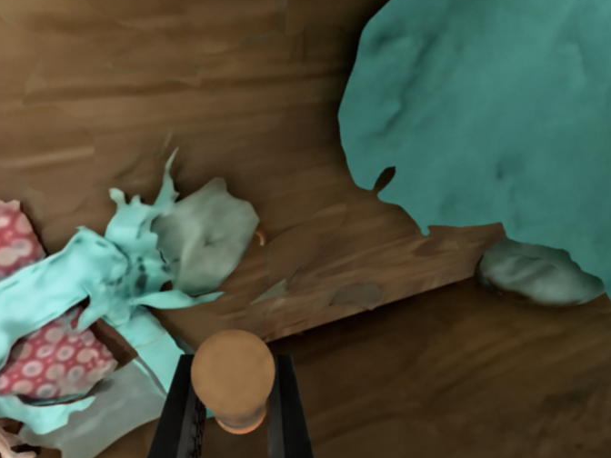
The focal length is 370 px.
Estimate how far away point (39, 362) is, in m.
0.205
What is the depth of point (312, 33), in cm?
16.4
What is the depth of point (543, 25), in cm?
18.4
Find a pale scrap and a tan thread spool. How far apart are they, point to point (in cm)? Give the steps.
Pale scrap: at (210, 224), depth: about 18.7 cm
Tan thread spool: at (240, 389), depth: about 8.8 cm
Offset across the image: about 5.3 cm
Depth offset = 18.7 - 8.8 = 9.9 cm
Distance = sqrt(offset across the image^2 + depth offset^2) = sqrt(5.3^2 + 9.9^2) = 11.2 cm
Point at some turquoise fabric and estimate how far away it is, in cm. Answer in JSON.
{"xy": [520, 46], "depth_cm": 18.7}
